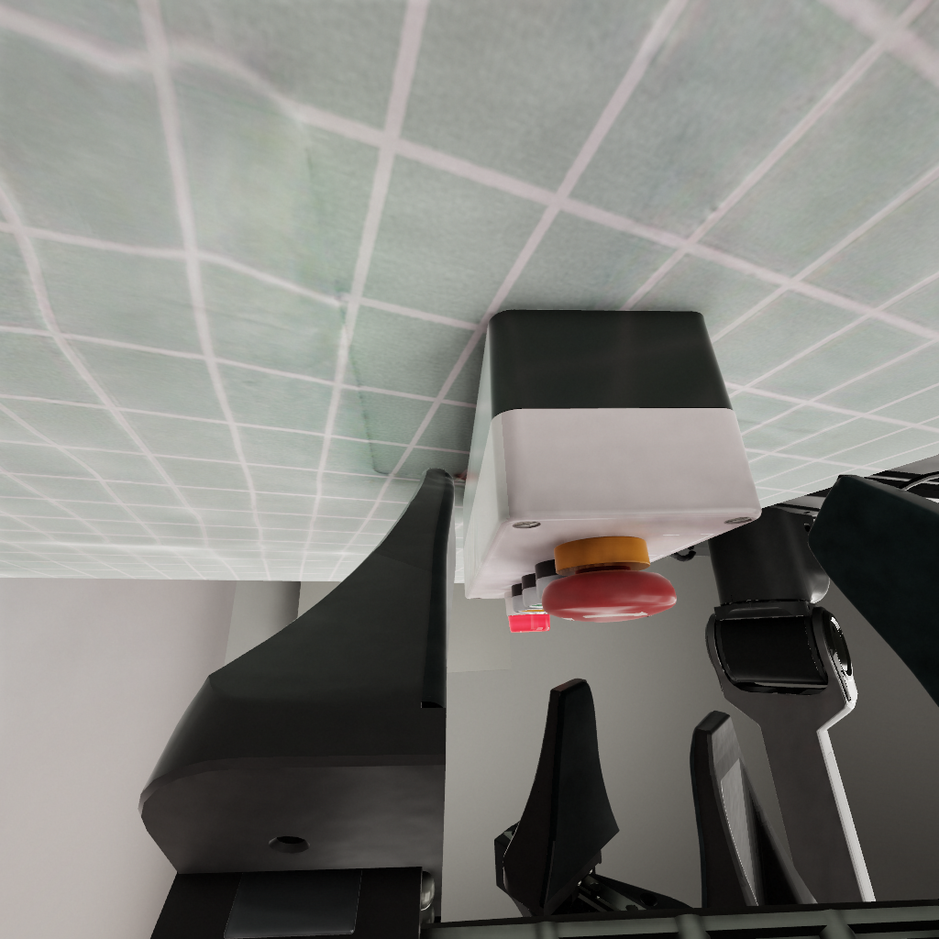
> What lateral correction lines the TCP up with the point at column 194, row 71?
Left 87 millimeters
> Does the end effector have to travel left to line up with the point at column 582, row 27? Reply YES or NO.
YES
> How far are you from the point at column 202, row 506? Measure from the fingertips.
Approximately 280 millimeters
> Do the fingers need to come up or go down in the wrist cam's view to aim at the point at column 194, row 71?
Up
> What's the approach distance from the fingertips to the point at column 194, row 71?
Approximately 11 millimeters
